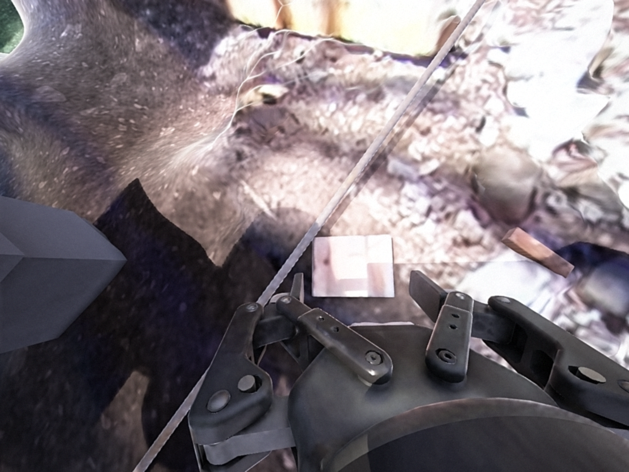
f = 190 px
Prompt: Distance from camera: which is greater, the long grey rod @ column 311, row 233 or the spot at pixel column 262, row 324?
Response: the long grey rod @ column 311, row 233

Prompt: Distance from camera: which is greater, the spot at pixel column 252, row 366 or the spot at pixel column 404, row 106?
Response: the spot at pixel column 404, row 106

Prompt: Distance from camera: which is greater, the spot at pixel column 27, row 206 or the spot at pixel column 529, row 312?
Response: the spot at pixel column 27, row 206

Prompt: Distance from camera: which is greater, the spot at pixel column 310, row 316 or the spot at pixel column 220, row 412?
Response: the spot at pixel column 310, row 316

